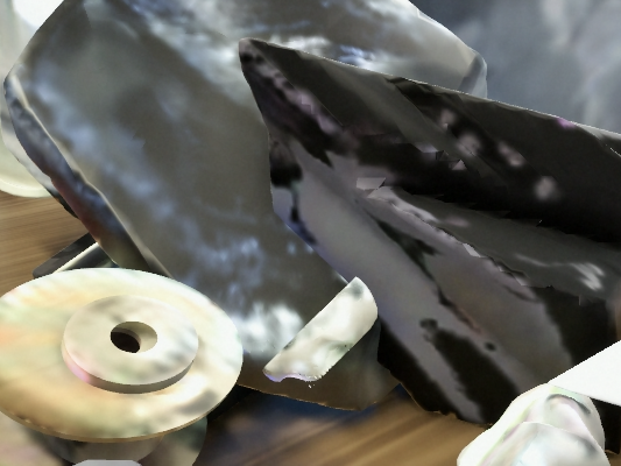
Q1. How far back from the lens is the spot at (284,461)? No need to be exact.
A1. Roughly 0.20 metres from the viewpoint.

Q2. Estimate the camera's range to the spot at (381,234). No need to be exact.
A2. About 0.20 metres from the camera.

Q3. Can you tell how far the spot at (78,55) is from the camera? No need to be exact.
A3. Approximately 0.22 metres.

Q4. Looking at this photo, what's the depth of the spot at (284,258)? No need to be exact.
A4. About 0.21 metres from the camera.

